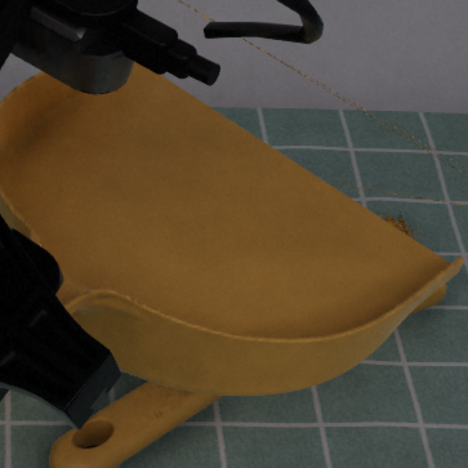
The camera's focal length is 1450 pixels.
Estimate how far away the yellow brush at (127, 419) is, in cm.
63.3
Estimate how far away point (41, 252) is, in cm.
41.4
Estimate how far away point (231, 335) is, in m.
0.508
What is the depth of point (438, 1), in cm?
78.7
